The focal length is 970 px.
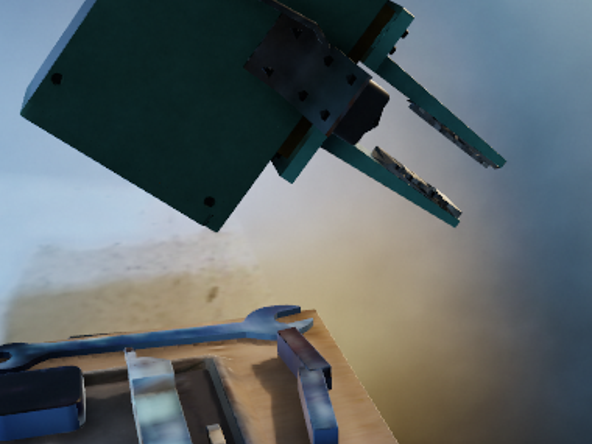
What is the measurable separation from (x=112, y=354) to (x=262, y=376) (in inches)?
4.02

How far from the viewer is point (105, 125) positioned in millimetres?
369

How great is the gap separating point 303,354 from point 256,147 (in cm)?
22.7

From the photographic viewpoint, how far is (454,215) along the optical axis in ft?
1.382

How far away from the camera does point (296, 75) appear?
0.371m

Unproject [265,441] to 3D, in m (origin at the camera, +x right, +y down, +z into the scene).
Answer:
(-0.016, 0.120, 0.527)

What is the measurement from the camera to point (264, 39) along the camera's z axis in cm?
36.6

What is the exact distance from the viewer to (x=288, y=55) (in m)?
0.370

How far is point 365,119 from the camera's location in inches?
14.12

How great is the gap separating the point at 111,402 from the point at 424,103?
0.282 m

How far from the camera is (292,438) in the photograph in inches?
20.86

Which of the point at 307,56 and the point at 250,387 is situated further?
the point at 250,387

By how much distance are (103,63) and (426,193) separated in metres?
0.145

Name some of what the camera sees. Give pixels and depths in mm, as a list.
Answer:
- small black box (61, 387): 554 mm
- steel spanner (22, 352): 622 mm

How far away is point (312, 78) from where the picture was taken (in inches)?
14.36

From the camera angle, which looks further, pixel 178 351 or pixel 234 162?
pixel 178 351

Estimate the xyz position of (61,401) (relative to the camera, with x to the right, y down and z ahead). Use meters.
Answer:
(-0.128, 0.098, 0.540)

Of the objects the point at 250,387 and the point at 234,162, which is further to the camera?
the point at 250,387
